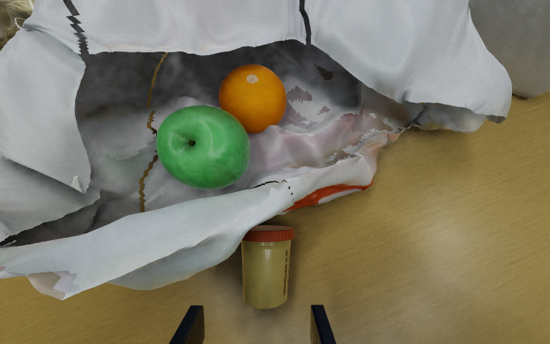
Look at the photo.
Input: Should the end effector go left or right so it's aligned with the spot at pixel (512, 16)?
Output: right
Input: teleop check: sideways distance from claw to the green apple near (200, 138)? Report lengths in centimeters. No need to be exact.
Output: left 5 centimetres
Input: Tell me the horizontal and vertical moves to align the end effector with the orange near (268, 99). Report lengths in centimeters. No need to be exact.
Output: right 0 centimetres, up 15 centimetres
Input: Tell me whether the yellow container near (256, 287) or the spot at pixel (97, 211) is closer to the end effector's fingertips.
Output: the yellow container near (256, 287)
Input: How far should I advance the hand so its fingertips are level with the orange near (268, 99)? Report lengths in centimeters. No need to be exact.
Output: 8 centimetres
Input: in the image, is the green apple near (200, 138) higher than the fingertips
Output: yes
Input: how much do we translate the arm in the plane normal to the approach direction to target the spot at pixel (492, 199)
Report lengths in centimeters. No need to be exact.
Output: right 25 centimetres, up 5 centimetres
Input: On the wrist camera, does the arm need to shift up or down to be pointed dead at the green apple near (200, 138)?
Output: up
